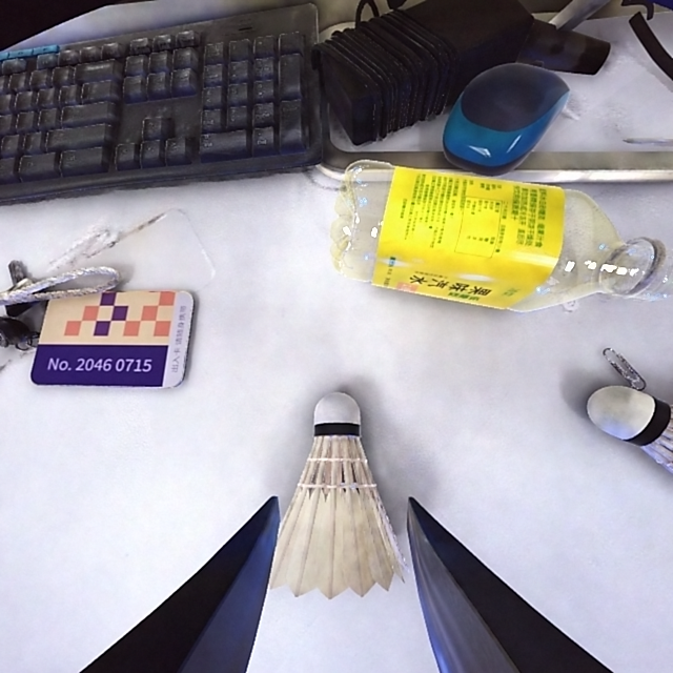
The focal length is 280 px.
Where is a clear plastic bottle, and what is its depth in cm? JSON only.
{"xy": [443, 239], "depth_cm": 12.8}
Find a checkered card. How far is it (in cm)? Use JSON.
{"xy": [92, 348], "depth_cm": 18.6}
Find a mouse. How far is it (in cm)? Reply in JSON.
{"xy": [497, 133], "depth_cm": 15.9}
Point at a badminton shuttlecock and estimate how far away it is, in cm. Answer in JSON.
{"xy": [343, 524], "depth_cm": 11.3}
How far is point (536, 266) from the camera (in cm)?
12.4
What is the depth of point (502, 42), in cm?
17.7
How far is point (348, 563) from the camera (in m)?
0.105
